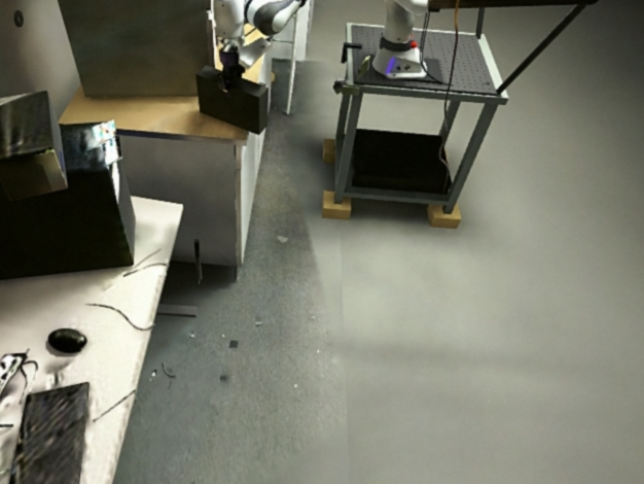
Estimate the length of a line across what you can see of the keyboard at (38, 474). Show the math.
True size ≈ 16.1 cm
Edge pixels: (11, 472), (80, 479)
Size in pixels = √((80 - 11)² + (479 - 472)²) = 69 px
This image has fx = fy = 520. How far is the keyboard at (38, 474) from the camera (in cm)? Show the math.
Distance = focal length · true size / size in pixels = 520 · 16.1 / 69 = 121.3 cm
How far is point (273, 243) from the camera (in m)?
2.54
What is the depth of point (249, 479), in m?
1.82
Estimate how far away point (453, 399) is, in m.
2.06
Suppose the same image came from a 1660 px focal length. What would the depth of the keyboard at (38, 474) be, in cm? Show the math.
Distance = focal length · true size / size in pixels = 1660 · 16.1 / 69 = 387.3 cm
